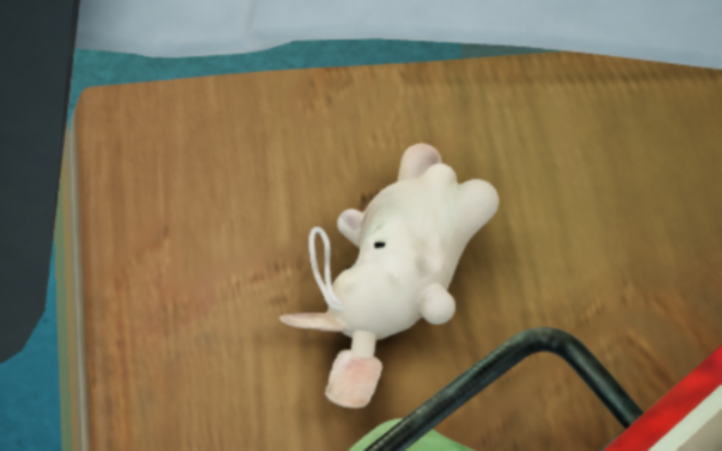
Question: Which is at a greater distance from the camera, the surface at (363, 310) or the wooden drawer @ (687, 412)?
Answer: the surface at (363, 310)

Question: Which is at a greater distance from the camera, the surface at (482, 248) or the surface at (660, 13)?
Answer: the surface at (482, 248)

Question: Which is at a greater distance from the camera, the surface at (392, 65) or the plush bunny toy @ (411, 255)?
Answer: the surface at (392, 65)

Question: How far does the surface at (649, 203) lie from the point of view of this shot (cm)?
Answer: 70.7 cm

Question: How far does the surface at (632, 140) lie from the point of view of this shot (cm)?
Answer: 72.5 cm

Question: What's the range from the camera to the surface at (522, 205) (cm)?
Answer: 70.4 cm

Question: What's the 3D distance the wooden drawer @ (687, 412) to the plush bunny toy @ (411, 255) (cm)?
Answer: 13.1 cm

